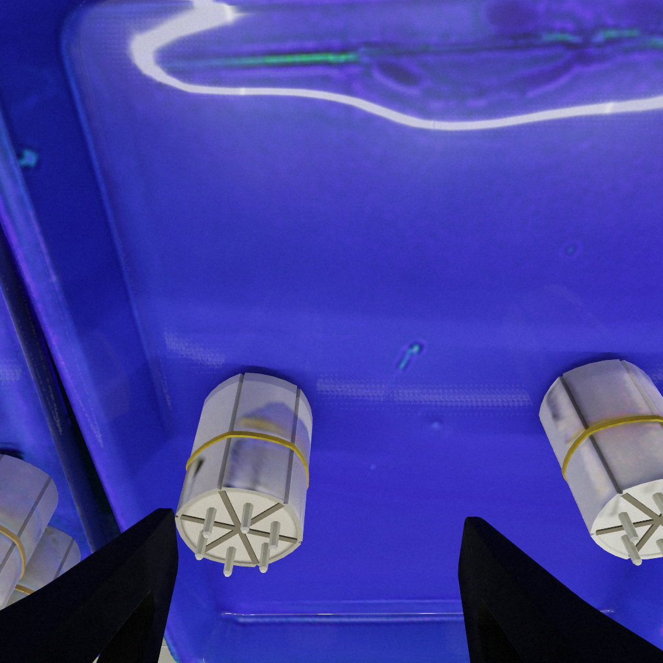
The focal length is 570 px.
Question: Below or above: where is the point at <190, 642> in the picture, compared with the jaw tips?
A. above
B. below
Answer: B

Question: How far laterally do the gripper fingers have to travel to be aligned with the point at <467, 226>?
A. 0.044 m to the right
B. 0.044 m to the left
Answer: A

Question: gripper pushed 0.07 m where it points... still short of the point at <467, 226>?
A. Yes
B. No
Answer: A

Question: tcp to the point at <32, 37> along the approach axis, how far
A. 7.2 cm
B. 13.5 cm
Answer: A

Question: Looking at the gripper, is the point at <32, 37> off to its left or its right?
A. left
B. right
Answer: A

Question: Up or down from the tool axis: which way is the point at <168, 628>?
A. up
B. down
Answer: B

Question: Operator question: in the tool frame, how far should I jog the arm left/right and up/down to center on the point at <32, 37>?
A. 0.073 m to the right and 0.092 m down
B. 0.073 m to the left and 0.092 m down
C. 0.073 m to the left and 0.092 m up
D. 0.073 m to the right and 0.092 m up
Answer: C

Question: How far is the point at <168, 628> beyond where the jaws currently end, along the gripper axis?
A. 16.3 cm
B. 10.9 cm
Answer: B

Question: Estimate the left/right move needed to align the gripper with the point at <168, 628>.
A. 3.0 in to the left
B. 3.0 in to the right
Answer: A

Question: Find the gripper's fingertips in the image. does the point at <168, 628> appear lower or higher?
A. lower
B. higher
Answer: A

